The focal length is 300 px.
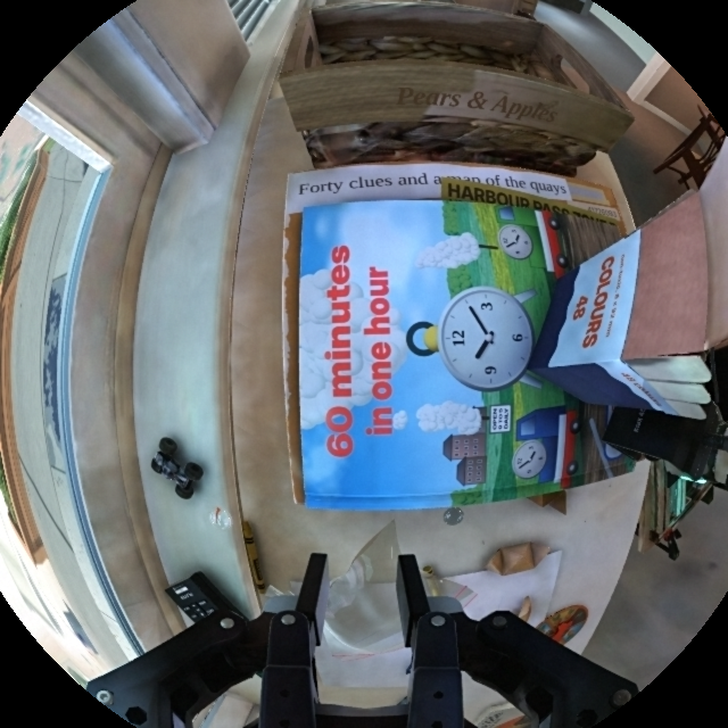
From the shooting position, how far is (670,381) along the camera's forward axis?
0.066 metres

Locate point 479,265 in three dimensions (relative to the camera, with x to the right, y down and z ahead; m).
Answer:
(0.073, -0.063, 0.171)

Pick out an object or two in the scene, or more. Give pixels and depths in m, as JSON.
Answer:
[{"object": "picture book", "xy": [443, 420], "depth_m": 0.169}, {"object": "yellow crayon", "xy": [247, 526], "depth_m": 0.234}]

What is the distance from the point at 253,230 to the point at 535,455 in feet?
0.983

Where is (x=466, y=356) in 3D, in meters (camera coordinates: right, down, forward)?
(0.062, -0.004, 0.170)

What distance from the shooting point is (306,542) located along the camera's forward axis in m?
0.236

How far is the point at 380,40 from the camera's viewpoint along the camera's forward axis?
18.2cm

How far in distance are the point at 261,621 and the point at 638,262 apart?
19.9cm

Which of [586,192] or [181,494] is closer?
[181,494]

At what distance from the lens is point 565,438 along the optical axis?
0.163m

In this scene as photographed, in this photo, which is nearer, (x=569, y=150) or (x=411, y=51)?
(x=569, y=150)

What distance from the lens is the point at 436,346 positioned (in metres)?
0.171

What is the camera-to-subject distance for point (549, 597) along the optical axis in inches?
8.27

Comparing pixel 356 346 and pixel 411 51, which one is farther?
pixel 411 51

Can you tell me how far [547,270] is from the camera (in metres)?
0.167

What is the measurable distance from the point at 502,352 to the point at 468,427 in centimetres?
5.1

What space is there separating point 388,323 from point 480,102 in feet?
0.574

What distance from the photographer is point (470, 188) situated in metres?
0.187
